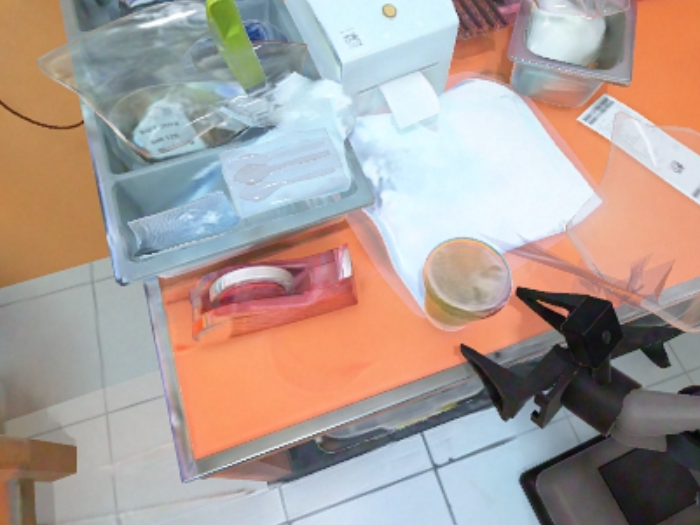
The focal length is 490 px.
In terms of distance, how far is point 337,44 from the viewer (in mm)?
574

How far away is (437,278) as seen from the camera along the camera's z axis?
50.5 centimetres

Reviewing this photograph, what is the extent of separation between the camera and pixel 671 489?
3.755 feet

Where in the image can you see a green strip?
(224, 35)

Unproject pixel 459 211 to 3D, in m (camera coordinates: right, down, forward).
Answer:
(0.141, -0.065, 0.626)

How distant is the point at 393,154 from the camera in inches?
24.97

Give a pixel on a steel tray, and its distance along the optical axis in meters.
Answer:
[613,49], 0.683 meters

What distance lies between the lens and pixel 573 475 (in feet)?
3.806

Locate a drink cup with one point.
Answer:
(451, 295)

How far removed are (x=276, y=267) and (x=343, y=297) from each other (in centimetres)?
8.5

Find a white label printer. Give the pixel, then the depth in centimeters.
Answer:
(363, 11), 58.4 centimeters

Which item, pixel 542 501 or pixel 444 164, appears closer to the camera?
pixel 444 164

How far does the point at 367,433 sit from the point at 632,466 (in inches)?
25.74

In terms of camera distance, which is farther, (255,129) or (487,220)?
(487,220)

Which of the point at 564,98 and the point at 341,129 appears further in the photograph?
the point at 564,98

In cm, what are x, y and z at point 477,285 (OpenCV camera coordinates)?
(13.0, 2.3, 50.4)

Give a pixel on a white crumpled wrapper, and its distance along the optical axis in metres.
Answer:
(337, 114), 0.549 metres

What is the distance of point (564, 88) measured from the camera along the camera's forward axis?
68.5 centimetres

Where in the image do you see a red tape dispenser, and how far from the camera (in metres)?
(320, 297), 0.548 metres

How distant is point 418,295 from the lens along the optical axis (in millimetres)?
597

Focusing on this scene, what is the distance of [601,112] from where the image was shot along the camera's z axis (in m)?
0.726

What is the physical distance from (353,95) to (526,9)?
28.8cm

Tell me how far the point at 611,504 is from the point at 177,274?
1108 millimetres
